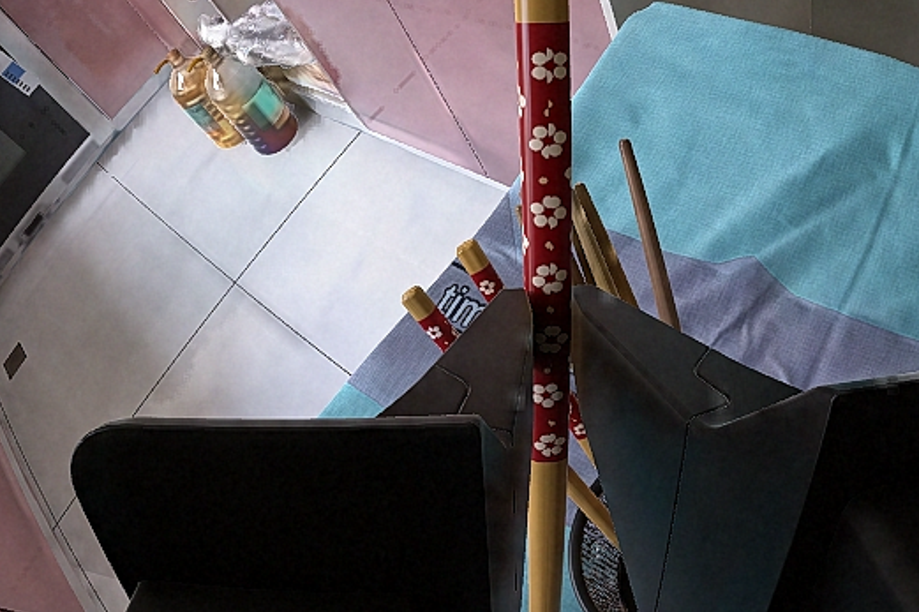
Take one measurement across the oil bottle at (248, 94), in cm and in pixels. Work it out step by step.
Actual size ≈ 14.5 cm
Edges: (225, 116), (266, 78)
Apparent size = sqrt((266 - 225)^2 + (116 - 78)^2) = 56 px
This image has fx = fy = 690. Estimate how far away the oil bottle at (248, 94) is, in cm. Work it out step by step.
Distance from the camera = focal length * actual size / apparent size = 690 * 14.5 / 56 = 178.7 cm
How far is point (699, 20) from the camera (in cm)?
51.8
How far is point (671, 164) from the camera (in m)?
0.453
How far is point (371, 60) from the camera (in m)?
1.275
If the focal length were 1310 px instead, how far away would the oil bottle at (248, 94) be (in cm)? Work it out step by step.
Distance from the camera = focal length * actual size / apparent size = 1310 * 14.5 / 56 = 339.2 cm
